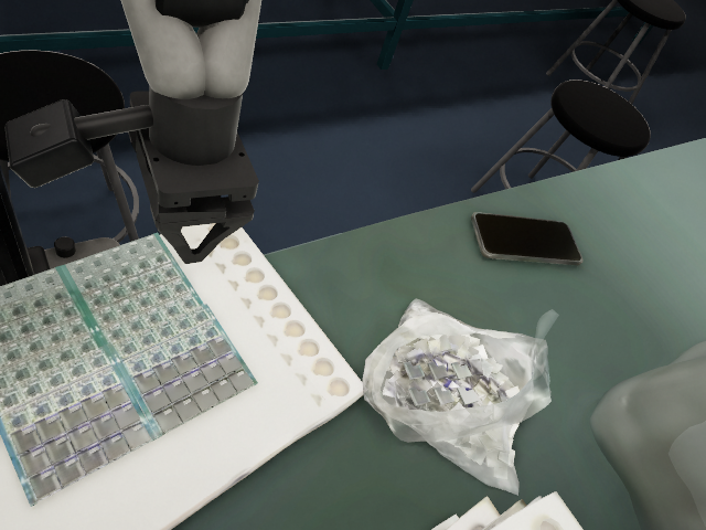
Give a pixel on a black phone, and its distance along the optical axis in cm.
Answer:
(547,241), 82.4 cm

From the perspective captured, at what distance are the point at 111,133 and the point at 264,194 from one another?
141.1cm

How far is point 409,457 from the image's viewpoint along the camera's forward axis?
1.907 feet

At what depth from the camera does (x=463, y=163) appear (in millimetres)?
2103

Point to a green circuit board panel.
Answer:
(89, 401)

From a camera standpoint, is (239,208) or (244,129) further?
(244,129)

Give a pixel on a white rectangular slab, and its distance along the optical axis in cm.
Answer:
(223, 452), 52.1 cm

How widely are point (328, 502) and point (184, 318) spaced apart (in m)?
0.237

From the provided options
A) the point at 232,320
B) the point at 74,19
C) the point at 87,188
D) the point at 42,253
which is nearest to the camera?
the point at 232,320

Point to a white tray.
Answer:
(303, 336)

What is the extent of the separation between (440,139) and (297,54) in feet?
2.208

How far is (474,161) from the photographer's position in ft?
6.986

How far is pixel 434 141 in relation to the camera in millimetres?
2135

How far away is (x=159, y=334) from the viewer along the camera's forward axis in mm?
569

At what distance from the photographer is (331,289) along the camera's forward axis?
68.1 cm

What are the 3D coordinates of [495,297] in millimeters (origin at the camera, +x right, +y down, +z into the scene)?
(192, 44, 745)

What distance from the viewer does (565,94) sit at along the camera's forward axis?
1.676 m

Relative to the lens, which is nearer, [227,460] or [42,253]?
[227,460]

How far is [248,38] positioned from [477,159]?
1903 millimetres

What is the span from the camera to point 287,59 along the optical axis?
7.209 feet

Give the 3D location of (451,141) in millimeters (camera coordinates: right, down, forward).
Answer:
(385, -479, 2164)
